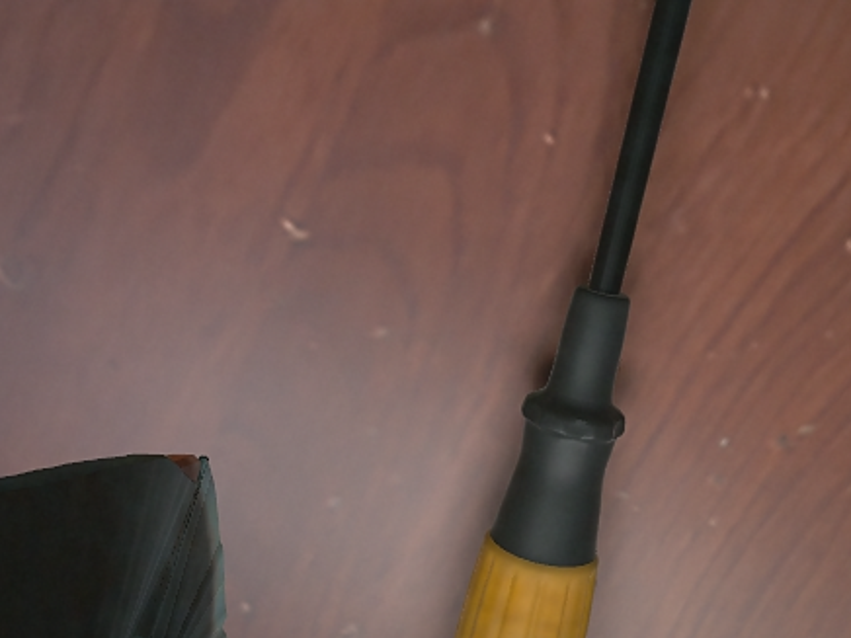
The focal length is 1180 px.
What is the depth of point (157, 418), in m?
0.195
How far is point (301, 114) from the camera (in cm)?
17.6
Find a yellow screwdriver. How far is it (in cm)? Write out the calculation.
Position in the image: (572, 414)
Endpoints: (521, 409), (623, 433)
Size in the image = sqrt((623 - 521)**2 + (433 - 409)**2) = 105 px
Actual size ~ 1.6 cm
Distance = focal length * actual size / size in the image = 1180 * 1.6 / 105 = 18.0 cm
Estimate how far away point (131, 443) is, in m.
0.196
